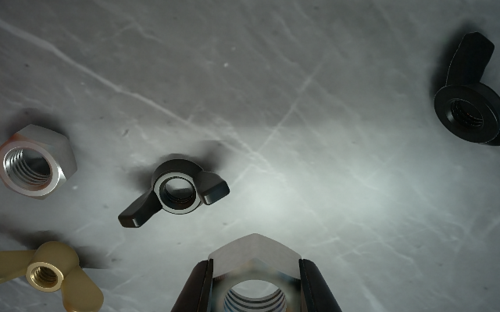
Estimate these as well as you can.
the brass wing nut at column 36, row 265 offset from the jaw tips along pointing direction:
36 mm
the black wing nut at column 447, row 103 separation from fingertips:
84 mm
